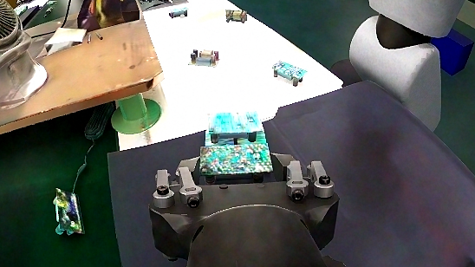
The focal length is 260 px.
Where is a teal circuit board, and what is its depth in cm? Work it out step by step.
Position in the image: (225, 159)
Edge pixels: (200, 166), (271, 162)
Span in the image = sqrt((271 - 200)**2 + (166 - 162)**2) = 71 px
Physical span ~ 6.0 cm
Depth = focal length * physical span / span in the image = 260 * 6.0 / 71 = 22.0 cm
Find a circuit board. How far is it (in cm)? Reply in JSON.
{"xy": [66, 208], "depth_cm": 25.4}
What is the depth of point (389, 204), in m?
0.232
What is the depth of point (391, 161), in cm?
27.8
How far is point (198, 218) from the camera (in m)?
0.098
